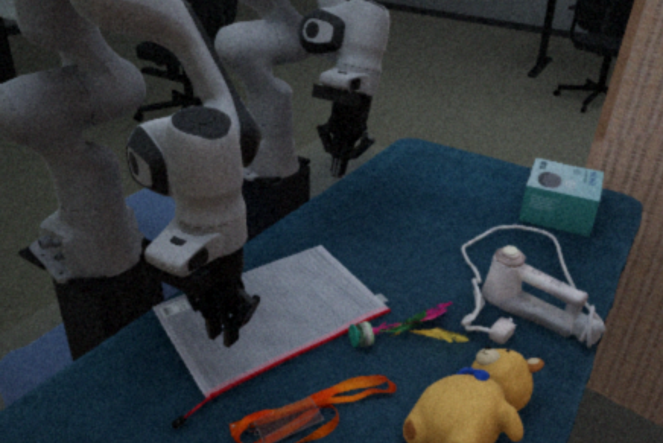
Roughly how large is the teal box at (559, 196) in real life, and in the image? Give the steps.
True size: about 16.3 cm
Endpoints: (524, 189), (598, 204)
Size in pixels = sqrt((598 - 524)^2 + (204 - 189)^2) = 76 px
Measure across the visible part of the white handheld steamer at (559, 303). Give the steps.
True size: about 21.7 cm
Endpoints: (489, 268), (605, 326)
Size in pixels = sqrt((605 - 489)^2 + (326 - 268)^2) = 130 px
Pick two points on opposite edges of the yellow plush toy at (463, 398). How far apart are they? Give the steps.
True size: about 12.9 cm
Endpoints: (427, 388), (518, 415)
Size in pixels = sqrt((518 - 427)^2 + (415 - 388)^2) = 95 px
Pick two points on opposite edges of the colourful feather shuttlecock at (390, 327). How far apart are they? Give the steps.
True size: about 15.8 cm
Endpoints: (350, 337), (436, 317)
Size in pixels = sqrt((436 - 350)^2 + (337 - 317)^2) = 88 px
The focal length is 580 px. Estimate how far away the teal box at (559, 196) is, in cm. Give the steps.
Distance from the camera = focal length * true size / size in pixels = 580 * 16.3 / 76 = 124.4 cm
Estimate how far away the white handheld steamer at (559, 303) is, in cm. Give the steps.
Distance from the camera = focal length * true size / size in pixels = 580 * 21.7 / 130 = 96.8 cm
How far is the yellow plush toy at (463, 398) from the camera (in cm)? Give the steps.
Distance from the camera = focal length * true size / size in pixels = 580 * 12.9 / 95 = 78.8 cm
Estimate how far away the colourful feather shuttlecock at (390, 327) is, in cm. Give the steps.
Distance from the camera = focal length * true size / size in pixels = 580 * 15.8 / 88 = 104.1 cm
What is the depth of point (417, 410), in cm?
79.0
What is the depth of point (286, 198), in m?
1.51
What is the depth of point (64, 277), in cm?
106.4
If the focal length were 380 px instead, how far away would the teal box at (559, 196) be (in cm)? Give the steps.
Distance from the camera = focal length * true size / size in pixels = 380 * 16.3 / 76 = 81.5 cm
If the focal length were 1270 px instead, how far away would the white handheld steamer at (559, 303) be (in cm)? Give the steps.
Distance from the camera = focal length * true size / size in pixels = 1270 * 21.7 / 130 = 212.0 cm
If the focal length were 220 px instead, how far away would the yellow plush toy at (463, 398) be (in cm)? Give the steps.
Distance from the camera = focal length * true size / size in pixels = 220 * 12.9 / 95 = 29.9 cm
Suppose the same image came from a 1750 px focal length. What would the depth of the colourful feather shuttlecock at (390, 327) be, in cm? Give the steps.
Distance from the camera = focal length * true size / size in pixels = 1750 * 15.8 / 88 = 314.2 cm
